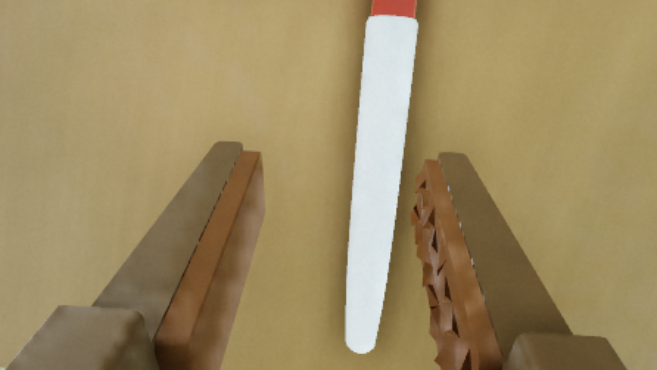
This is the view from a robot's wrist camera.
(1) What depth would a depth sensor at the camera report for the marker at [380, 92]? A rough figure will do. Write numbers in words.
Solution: ten centimetres
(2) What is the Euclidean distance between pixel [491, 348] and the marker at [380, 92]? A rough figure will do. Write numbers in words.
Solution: seven centimetres
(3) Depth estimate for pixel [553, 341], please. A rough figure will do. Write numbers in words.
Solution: three centimetres
